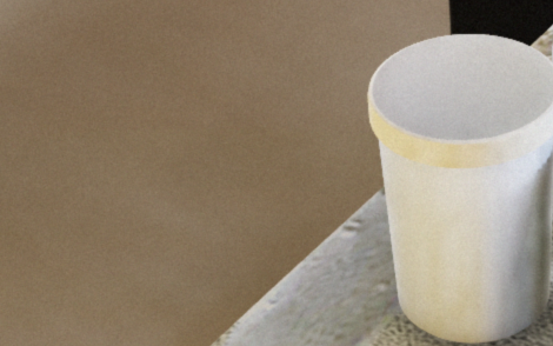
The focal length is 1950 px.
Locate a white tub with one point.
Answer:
(499, 148)

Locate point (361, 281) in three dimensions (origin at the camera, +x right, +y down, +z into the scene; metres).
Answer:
(0.044, 0.057, 1.015)

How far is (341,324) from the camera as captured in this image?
38.99 inches

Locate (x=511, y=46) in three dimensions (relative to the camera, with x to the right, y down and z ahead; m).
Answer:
(0.113, -0.061, 0.941)

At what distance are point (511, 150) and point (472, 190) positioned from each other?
1.11 inches

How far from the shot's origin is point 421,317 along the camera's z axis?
97.0 cm

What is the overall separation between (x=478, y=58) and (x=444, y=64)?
0.02 meters

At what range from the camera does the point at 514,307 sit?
0.96m

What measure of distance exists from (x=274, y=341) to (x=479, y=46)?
0.595 ft

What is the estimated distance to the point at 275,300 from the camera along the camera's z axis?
1.01 m

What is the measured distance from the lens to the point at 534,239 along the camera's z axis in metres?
0.94

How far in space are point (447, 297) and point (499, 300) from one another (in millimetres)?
25

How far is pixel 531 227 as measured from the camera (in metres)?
0.93

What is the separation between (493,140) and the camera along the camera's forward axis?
0.88 metres

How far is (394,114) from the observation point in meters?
0.91
